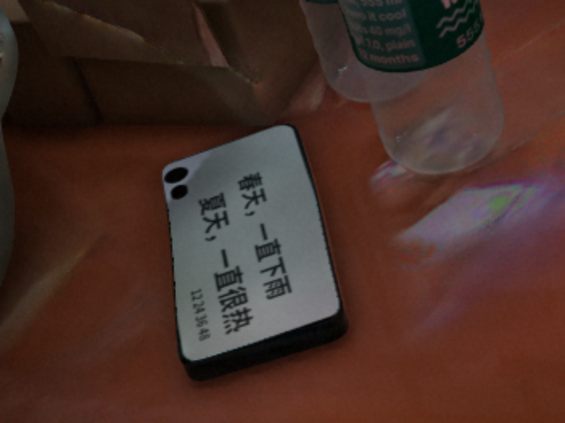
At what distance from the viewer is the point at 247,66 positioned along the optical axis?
2.356 ft

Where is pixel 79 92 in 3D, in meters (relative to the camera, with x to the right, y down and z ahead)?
(-0.112, -0.065, 0.778)

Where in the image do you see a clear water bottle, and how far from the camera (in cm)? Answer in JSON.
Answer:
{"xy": [400, 2], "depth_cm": 60.1}

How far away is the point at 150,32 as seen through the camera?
700 mm

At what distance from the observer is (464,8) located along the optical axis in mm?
614

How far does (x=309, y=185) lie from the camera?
2.192 ft

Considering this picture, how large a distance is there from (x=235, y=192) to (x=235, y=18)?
0.089 meters

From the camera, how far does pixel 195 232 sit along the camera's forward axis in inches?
26.25

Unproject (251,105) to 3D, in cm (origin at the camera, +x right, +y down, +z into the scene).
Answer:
(-1.6, -5.5, 73.5)

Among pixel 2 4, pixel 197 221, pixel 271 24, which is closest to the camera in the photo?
pixel 197 221

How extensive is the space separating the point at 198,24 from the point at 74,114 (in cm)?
13.6

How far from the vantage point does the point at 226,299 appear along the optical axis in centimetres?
62.2

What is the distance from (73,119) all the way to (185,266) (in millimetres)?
180

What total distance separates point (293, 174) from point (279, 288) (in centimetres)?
8.1

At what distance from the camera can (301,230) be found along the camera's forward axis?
644 mm

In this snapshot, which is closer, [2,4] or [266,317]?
[266,317]

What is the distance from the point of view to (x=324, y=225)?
64.4cm

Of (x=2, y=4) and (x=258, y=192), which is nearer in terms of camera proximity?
(x=258, y=192)
